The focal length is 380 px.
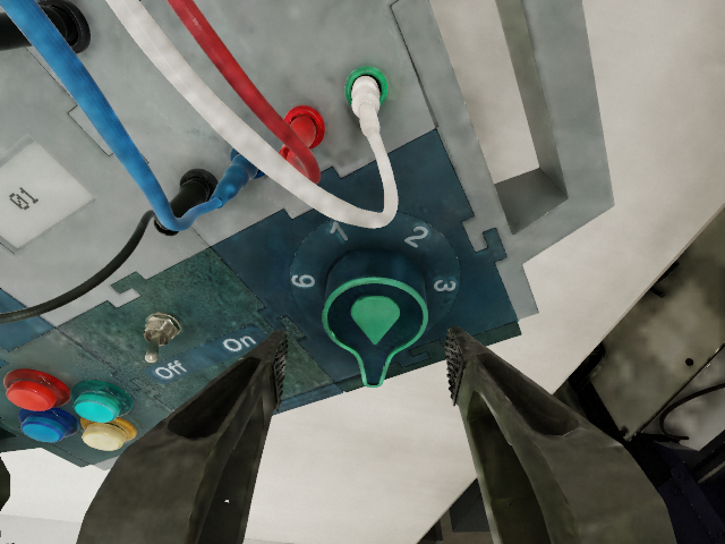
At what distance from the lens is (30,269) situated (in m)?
0.163

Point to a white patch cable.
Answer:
(153, 35)

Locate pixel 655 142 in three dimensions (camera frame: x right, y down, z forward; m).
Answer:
(0.167, -0.074, 0.214)

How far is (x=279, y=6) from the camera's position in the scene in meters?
0.106

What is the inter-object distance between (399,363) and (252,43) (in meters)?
0.152

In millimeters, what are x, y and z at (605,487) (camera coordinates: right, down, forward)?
(48, 43, 75)

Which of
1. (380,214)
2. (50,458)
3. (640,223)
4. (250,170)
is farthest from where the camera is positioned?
(50,458)

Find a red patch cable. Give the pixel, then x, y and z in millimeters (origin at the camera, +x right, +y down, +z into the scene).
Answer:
[236,71], at (-16, -25, 46)

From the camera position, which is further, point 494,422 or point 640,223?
point 640,223

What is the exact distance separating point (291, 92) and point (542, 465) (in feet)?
0.401

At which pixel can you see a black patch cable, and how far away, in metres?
(90, 286), 0.075 metres

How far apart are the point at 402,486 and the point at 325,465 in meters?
0.107

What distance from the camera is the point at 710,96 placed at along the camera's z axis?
20.0 centimetres

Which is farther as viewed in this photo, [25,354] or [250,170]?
[25,354]

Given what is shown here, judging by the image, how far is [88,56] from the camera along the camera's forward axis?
11.4 centimetres

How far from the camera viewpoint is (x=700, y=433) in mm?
462

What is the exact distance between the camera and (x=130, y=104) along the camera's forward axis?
0.122 meters

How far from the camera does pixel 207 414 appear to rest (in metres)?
0.106

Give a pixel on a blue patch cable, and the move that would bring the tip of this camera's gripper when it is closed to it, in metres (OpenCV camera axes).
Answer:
(27, 20), offset (-0.031, -0.048, -0.114)

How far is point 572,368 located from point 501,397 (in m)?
0.280

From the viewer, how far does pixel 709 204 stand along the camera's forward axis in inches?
9.31
